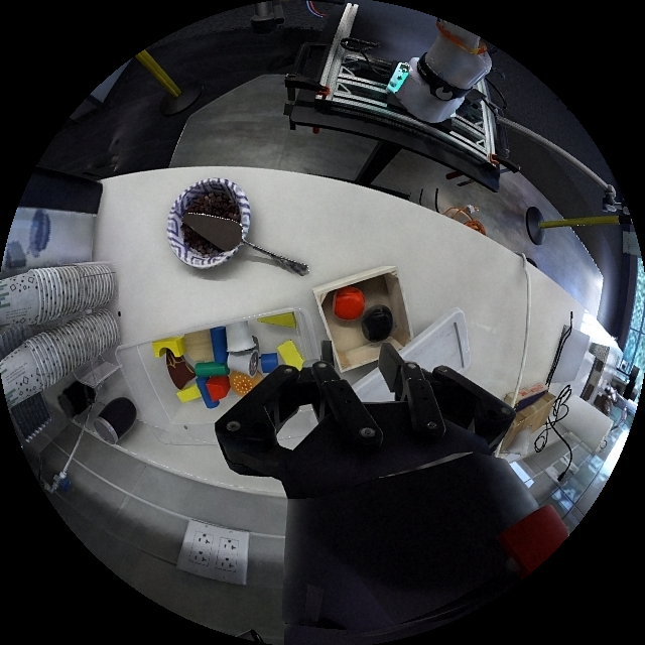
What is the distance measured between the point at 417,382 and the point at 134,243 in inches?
19.83

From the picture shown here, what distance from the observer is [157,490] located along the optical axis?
0.908 ft

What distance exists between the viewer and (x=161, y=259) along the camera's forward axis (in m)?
0.33

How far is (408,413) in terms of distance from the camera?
0.287 feet

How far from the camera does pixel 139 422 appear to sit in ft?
1.34

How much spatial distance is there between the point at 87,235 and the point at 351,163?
4.149 ft

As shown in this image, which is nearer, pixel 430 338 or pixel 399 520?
pixel 399 520

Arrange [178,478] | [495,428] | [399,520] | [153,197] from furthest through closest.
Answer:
[178,478]
[153,197]
[495,428]
[399,520]

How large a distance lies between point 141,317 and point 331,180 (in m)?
0.45

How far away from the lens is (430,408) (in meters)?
0.08

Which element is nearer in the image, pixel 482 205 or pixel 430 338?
pixel 430 338

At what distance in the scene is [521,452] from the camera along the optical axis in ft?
1.33

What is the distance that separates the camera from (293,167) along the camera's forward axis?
1039 mm

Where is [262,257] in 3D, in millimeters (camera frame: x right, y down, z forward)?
(-99, -108, 353)

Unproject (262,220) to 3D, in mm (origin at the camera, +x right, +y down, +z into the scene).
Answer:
(-99, -169, 336)

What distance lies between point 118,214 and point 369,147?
4.288 feet

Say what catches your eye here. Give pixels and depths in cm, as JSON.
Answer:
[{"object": "coffee pod", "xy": [245, 361], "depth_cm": 34.6}, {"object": "patterned dish", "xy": [177, 246], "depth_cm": 30.0}, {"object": "stanchion", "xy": [180, 111], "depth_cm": 79.8}]

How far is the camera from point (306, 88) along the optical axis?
0.30m
